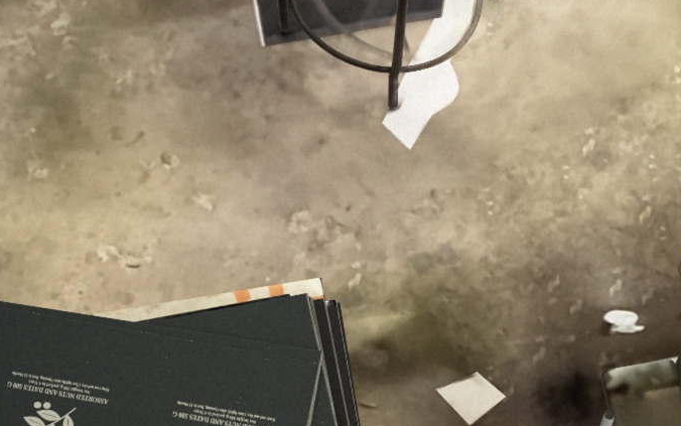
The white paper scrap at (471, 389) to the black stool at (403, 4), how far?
The straight-line distance between the white paper scrap at (471, 389) and the black stool at (403, 4) is 0.78 m.
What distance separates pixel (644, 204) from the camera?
Pixel (644, 204) lies at roughly 5.17 m from the camera.
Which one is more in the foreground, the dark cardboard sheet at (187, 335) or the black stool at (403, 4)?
Looking at the dark cardboard sheet at (187, 335) and the black stool at (403, 4), what sits nearer the lens is the dark cardboard sheet.
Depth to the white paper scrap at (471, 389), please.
Relative to the camera, the white paper scrap at (471, 389) sits at a depth of 4.99 m.
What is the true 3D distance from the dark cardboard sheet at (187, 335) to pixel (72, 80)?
distance from the dark cardboard sheet at (187, 335) to pixel (72, 80) is roughly 1.32 m
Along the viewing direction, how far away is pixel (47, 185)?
From where the picture was taken, pixel (47, 185) is about 5.17 m away.
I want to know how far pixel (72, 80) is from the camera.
The z-distance from the camera to pixel (72, 80) is 5.27 m.
